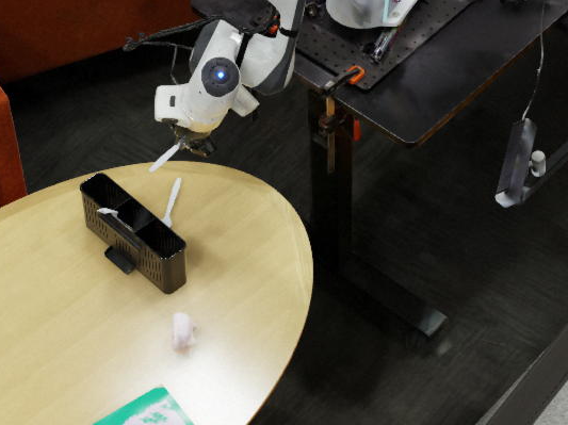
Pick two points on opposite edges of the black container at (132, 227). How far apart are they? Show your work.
Physical span ≈ 28.0 cm
Opposite edges: (81, 183), (186, 274)
Span in the image = √((186 − 81)² + (274 − 183)²) = 139 px
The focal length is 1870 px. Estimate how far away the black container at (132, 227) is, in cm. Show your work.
Depth = focal length × physical span ÷ span in the image = 1870 × 28.0 ÷ 139 = 376.7 cm
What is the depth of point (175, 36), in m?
4.83
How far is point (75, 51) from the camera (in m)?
4.51
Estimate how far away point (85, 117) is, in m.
4.66
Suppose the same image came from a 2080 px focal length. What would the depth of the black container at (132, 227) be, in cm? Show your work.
Depth = focal length × physical span ÷ span in the image = 2080 × 28.0 ÷ 139 = 419.0 cm
